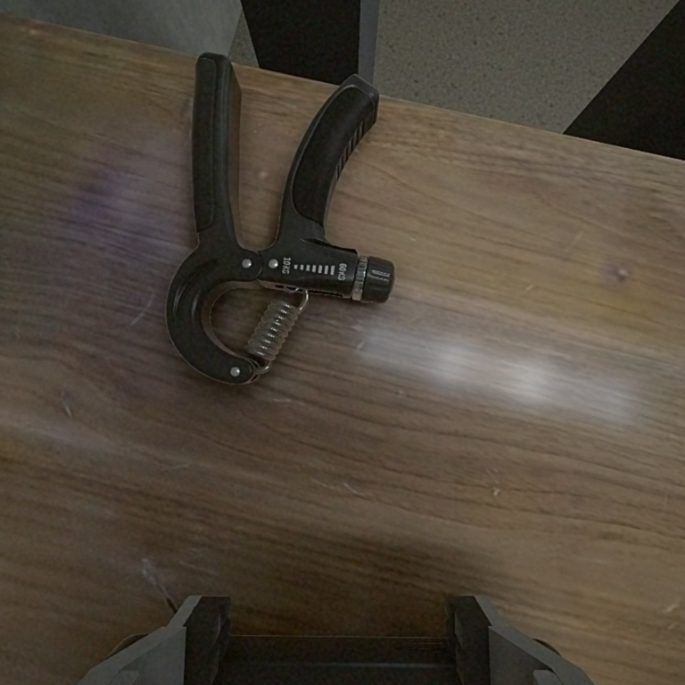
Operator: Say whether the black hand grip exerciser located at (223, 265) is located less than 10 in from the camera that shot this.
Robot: Yes.
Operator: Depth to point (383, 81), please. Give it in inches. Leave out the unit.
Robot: 44.6
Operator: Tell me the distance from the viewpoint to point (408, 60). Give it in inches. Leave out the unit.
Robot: 44.9
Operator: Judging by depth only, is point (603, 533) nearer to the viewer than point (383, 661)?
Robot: No.
